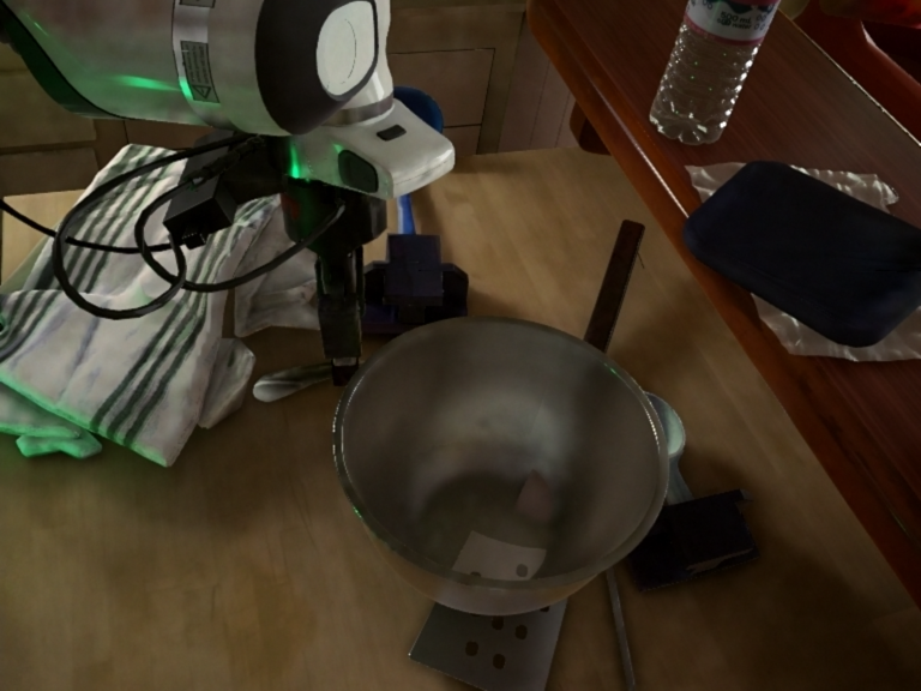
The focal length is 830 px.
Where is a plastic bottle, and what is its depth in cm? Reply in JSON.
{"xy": [702, 44], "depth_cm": 63.8}
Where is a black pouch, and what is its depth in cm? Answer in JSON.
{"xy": [854, 296], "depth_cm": 57.3}
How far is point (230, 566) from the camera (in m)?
0.577
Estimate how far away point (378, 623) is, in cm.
56.5
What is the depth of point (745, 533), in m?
0.601
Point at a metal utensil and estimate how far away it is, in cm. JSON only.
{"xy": [294, 376], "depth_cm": 68.0}
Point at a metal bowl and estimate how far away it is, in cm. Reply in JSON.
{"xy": [457, 424], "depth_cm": 65.0}
